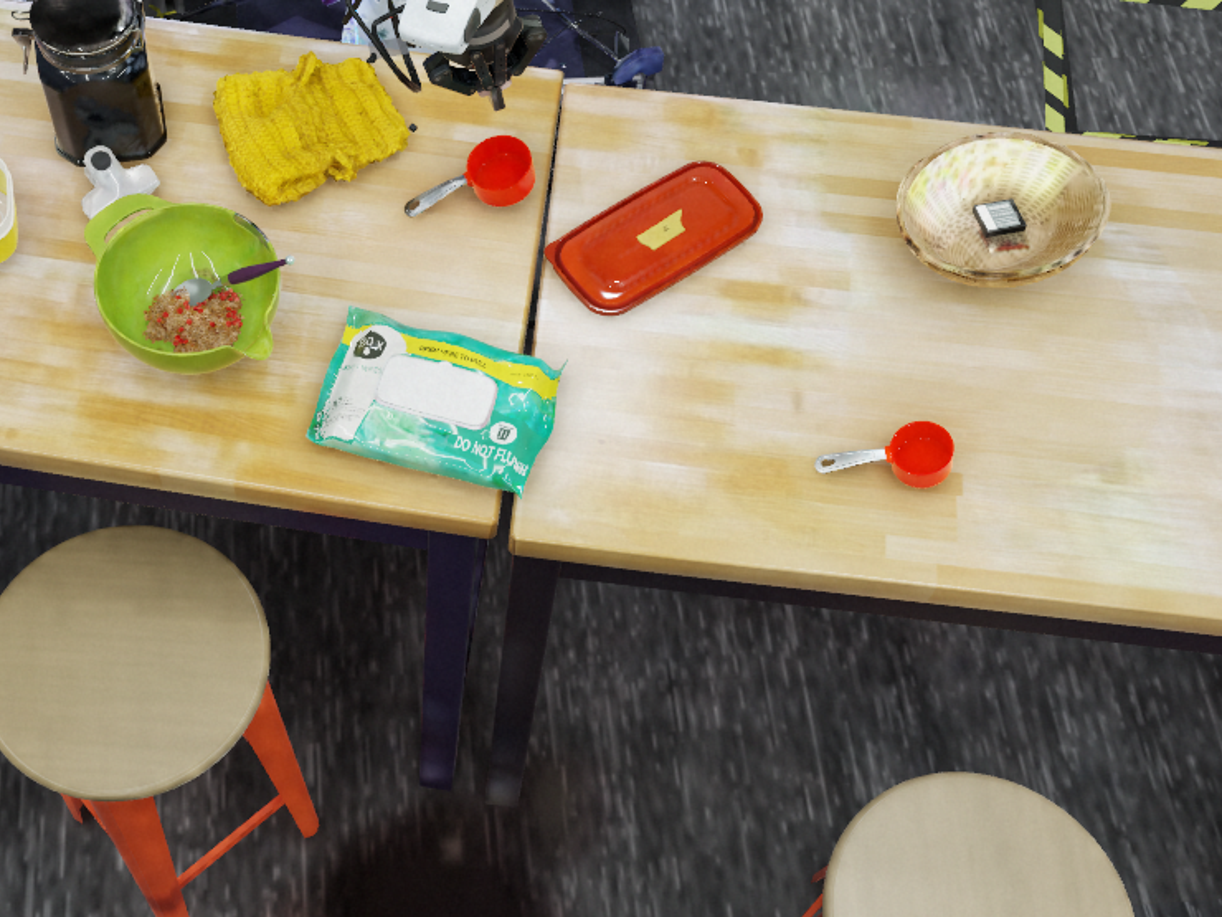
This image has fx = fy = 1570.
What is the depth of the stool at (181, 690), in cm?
175.2
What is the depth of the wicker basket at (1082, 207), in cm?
160.7
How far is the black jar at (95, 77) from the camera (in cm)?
165.6
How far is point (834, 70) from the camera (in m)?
3.137
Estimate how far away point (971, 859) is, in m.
1.729
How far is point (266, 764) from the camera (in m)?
2.049
